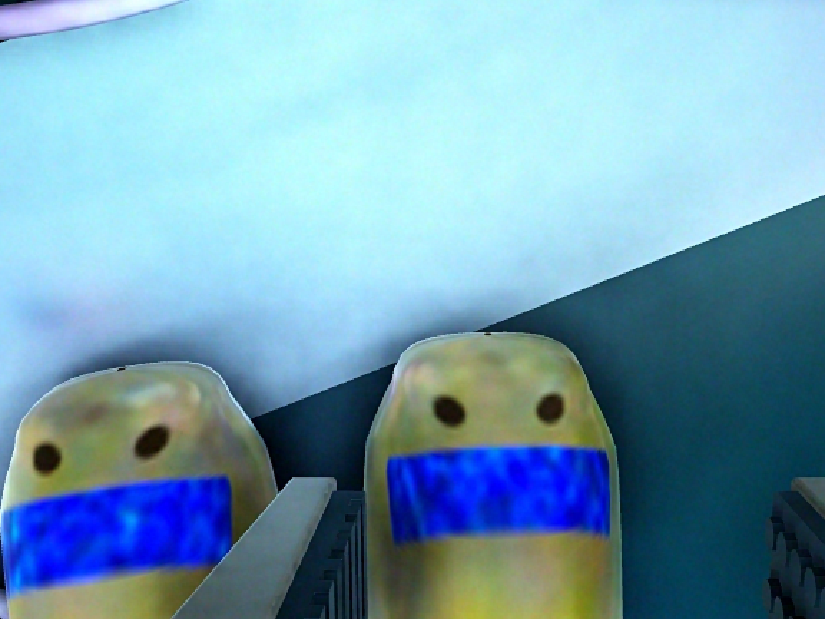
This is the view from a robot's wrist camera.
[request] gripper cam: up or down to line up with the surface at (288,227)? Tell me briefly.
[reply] Up, in the camera frame.
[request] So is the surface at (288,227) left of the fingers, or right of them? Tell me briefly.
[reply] The answer is left.
